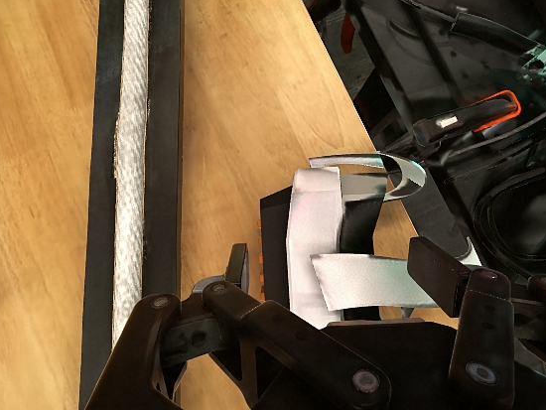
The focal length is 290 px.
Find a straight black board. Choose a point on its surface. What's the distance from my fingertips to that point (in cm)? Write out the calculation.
Where the fingertips would meet: pixel (324, 246), depth ~ 16.3 cm
Straight black board: pixel (158, 253), depth ~ 22.3 cm
Forward = object depth - fingertip depth = 22.3 - 16.3 = 6.0 cm
Right of the fingertips ~ -11.9 cm
Down from the fingertips ~ 1.6 cm
Total distance = sqrt(forward**2 + right**2 + down**2) = sqrt(6.0**2 + (-11.9)**2 + 1.6**2) = 13.4 cm
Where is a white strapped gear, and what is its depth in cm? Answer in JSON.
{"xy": [324, 288], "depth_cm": 18.6}
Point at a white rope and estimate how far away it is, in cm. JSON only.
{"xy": [127, 291], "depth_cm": 20.6}
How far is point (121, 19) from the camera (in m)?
0.243
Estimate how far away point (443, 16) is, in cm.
28.0
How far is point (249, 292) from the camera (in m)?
0.278
